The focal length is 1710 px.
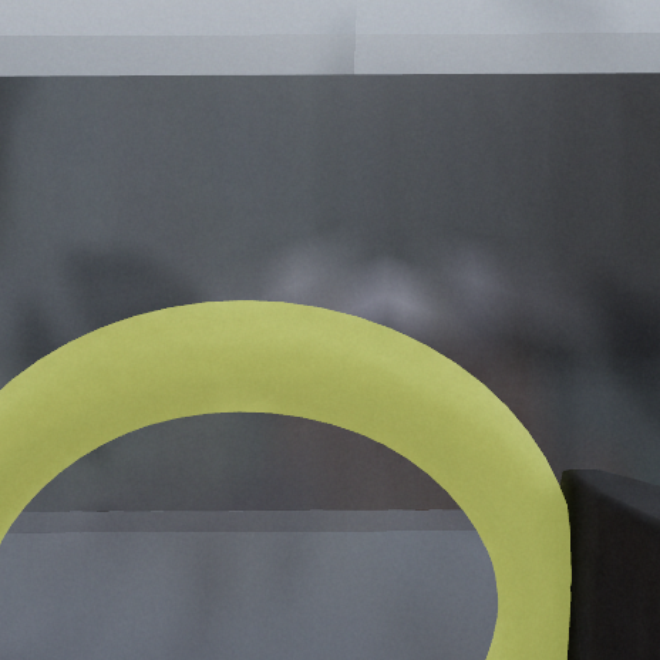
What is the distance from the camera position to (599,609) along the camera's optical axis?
0.087 metres

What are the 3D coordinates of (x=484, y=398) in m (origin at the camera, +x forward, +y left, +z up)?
(0.096, -0.009, -0.004)

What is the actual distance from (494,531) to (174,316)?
0.022m

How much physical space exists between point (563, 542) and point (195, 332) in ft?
0.079

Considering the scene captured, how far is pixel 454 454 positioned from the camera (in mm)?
93

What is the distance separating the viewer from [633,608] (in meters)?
0.079

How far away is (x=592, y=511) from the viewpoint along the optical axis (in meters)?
0.088

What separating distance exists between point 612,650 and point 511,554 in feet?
0.045

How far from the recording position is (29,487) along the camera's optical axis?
95mm

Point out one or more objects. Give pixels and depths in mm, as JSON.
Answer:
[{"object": "yellow ring", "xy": [14, 447], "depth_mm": 94}]

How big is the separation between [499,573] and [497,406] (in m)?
0.010

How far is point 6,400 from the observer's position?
9.5 centimetres

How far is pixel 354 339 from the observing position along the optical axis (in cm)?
9.3

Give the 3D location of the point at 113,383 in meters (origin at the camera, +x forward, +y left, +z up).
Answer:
(0.092, 0.012, -0.003)

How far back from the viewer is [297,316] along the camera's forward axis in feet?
0.307
